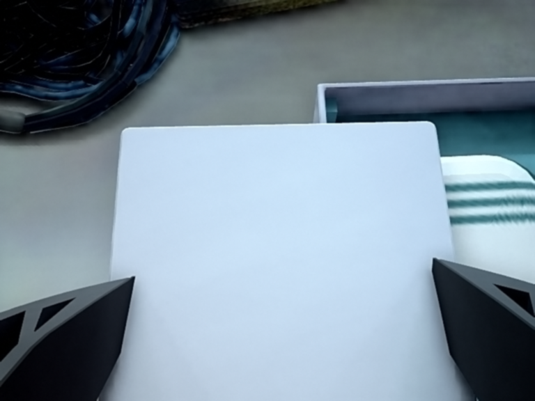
Q: Which ways, and how much each, should the gripper shift so its fingertips land on the dark cord at <26, 122>? (in cm)
A: left by 8.7, up by 2.3, forward by 8.3
